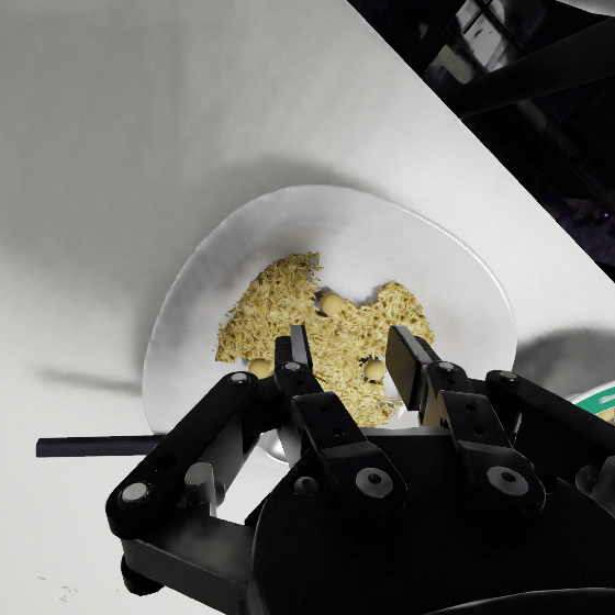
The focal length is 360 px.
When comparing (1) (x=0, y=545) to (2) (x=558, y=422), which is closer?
(2) (x=558, y=422)

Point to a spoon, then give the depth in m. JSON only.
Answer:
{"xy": [54, 448], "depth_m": 0.191}

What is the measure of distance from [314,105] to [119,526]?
206mm

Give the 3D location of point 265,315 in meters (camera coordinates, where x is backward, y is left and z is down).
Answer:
(-0.227, 0.027, 0.006)

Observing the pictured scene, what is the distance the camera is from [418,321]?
0.776 feet

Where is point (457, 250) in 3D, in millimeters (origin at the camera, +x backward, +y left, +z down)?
(-194, -77, -28)

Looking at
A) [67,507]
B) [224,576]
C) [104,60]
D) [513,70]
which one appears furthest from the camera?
[513,70]

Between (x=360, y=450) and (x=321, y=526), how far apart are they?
0.017 meters

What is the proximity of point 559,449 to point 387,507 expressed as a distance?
0.067 meters

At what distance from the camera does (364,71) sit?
0.649 feet

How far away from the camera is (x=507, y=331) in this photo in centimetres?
21.2

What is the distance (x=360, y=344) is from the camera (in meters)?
0.239

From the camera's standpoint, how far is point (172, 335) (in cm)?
20.1

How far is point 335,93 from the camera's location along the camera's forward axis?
200 mm

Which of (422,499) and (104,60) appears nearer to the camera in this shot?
(422,499)

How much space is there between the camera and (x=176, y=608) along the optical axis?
340mm

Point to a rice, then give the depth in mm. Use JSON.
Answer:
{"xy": [360, 406], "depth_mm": 258}

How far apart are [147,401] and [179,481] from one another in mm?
152

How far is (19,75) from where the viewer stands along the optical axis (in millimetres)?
183
